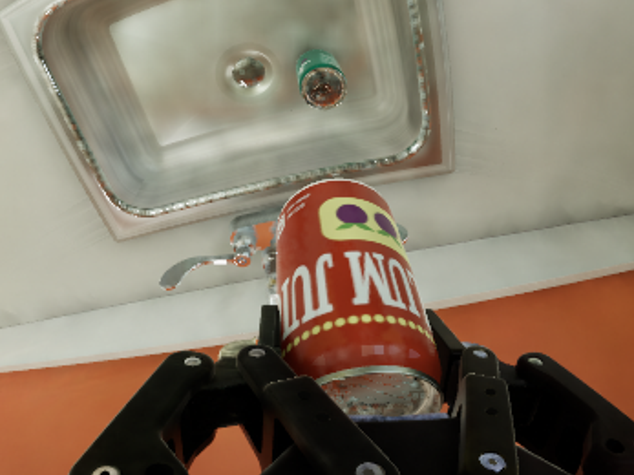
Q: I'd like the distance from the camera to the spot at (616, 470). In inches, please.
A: 2.7 in
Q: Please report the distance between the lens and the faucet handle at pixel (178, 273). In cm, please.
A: 49.6 cm
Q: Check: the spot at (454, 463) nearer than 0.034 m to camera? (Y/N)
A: N
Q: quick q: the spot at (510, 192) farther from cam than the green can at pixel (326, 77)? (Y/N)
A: Y
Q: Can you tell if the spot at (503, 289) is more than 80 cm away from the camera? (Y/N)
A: N
